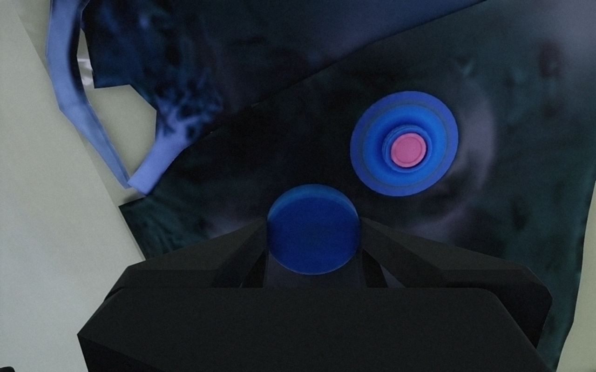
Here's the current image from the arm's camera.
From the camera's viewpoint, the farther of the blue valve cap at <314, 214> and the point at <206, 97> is the point at <206, 97>.
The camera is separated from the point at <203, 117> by 17cm.
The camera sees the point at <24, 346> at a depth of 23cm.
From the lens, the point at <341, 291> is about 6cm away.
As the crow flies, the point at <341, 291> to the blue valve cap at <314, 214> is 7cm.
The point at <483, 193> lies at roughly 18cm from the camera.
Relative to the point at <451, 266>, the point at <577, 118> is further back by 10cm.
